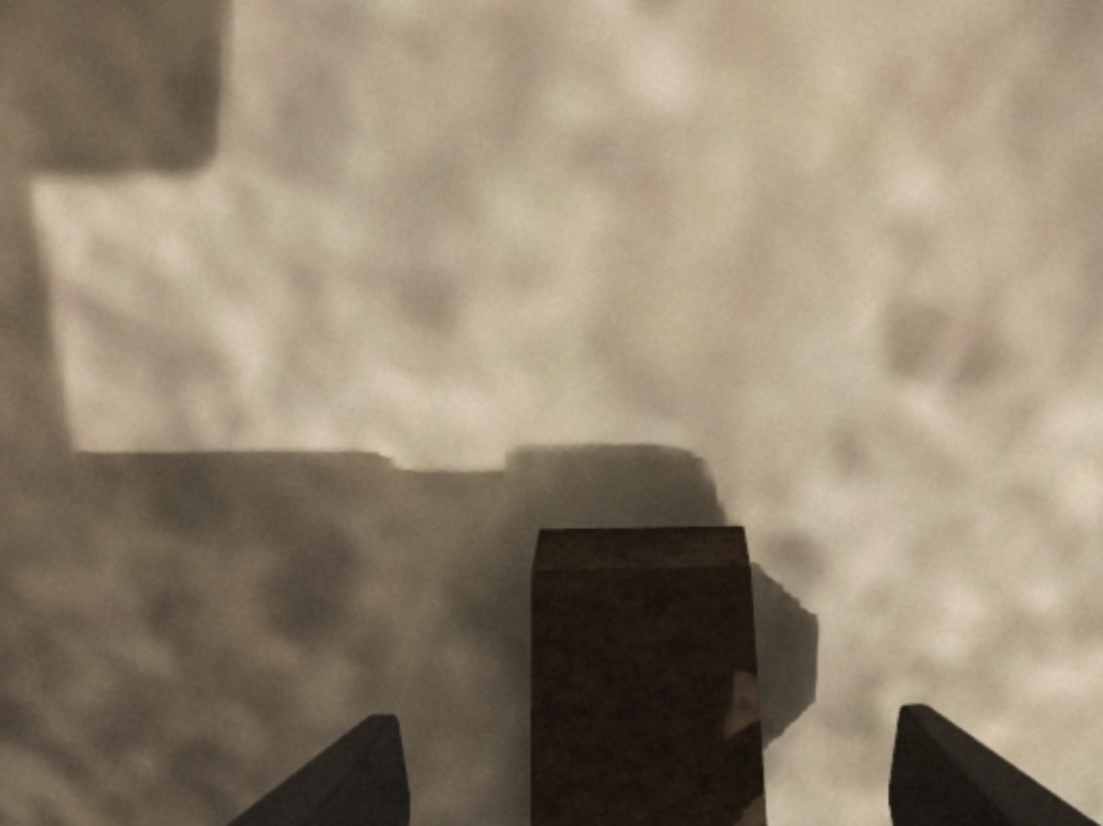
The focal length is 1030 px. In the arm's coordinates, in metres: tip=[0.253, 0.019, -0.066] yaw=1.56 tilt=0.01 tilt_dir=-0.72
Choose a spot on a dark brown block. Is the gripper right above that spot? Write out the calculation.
Dark brown block: pixel (652, 752)
Spot straight below the gripper: (650, 694)
Offset right in the picture ≈ 0.000 m
Offset up in the picture ≈ -0.010 m
Picture right, in the arm's axes = (cos(yaw), sin(yaw)) = (cos(1.56), sin(1.56)) = (0.011, 1.000)
Picture up, in the arm's axes = (-sin(yaw), cos(yaw)) = (-1.000, 0.011)
Move = offset right · picture right + offset up · picture up = 0.000 · (0.011, 1.000) + (-0.010) · (-1.000, 0.011) = (0.010, 0.000) m
New position = tip + move = (0.253, 0.019) + (0.010, 0.000) = (0.263, 0.019) m
Distance to move = √(0.010² + 0.000²) = 0.010 m
Lined up (within 0.02 m)? 0.010 < 0.02, so yes
